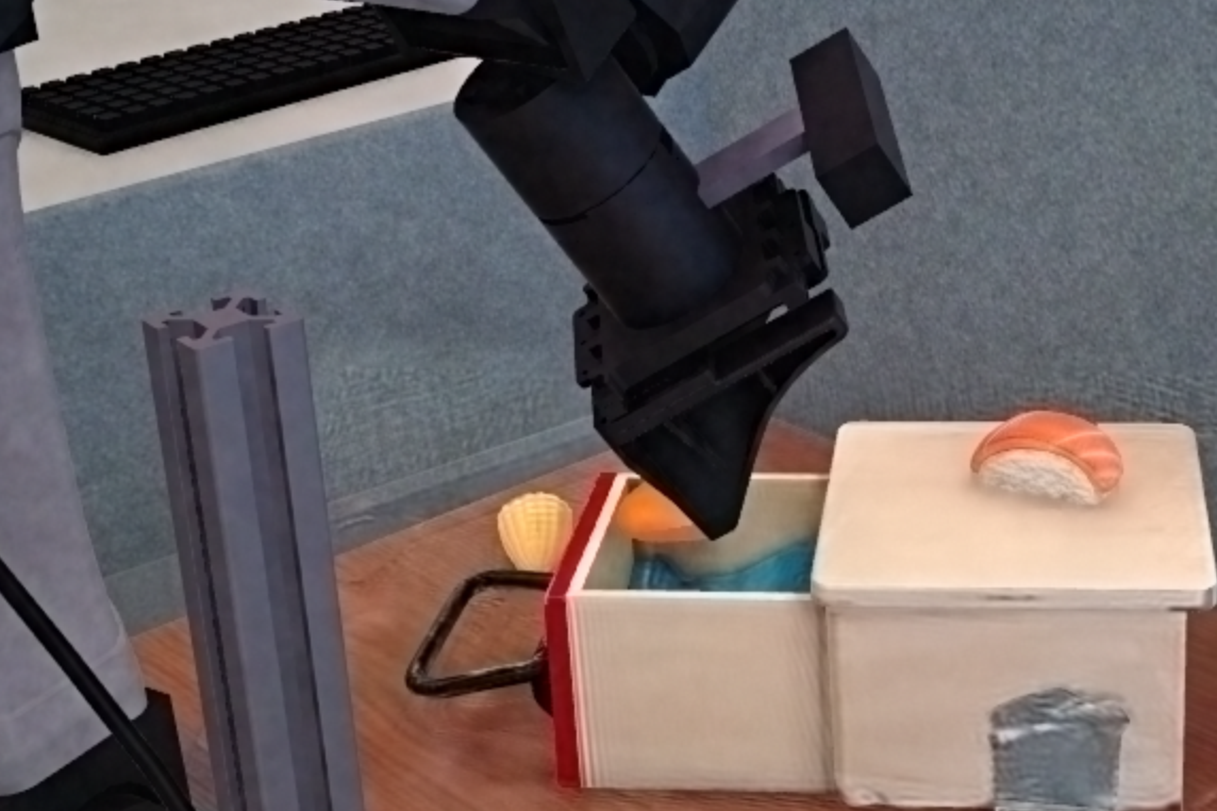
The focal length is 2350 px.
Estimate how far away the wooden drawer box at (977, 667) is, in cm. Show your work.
True size ≈ 13.3 cm
Opposite edges: (828, 666), (1185, 670)
Apparent size = √((1185 − 828)² + (670 − 666)²) = 357 px
Depth = focal length × true size / apparent size = 2350 × 13.3 / 357 = 87.5 cm
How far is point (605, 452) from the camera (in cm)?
120.9
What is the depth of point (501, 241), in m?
1.272
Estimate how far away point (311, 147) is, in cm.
120.4
